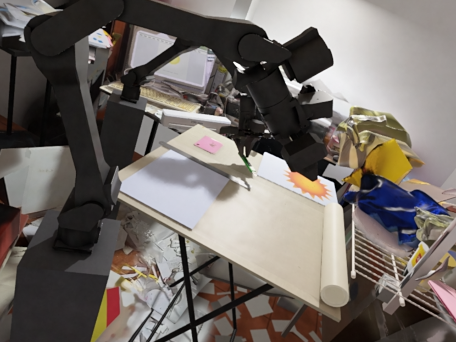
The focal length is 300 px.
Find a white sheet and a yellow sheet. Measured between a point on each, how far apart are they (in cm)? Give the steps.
White sheet: at (191, 194), depth ≈ 81.7 cm
Yellow sheet: at (380, 158), depth ≈ 94.2 cm
Gap across the image ≈ 57.5 cm
Depth gap = 94.2 - 81.7 = 12.5 cm
Straight-line distance = √(gap across the image² + depth gap²) = √(57.5² + 12.5²) = 58.8 cm
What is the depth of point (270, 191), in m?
0.992
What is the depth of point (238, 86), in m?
0.454
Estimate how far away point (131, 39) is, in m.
1.805
